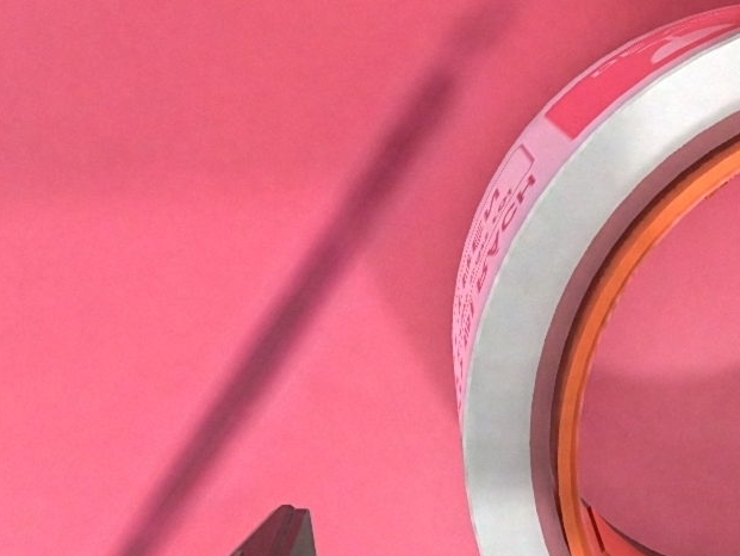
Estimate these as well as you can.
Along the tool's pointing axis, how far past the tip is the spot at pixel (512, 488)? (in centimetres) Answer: 1.7 centimetres
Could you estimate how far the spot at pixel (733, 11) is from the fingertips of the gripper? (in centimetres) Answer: 7.9 centimetres
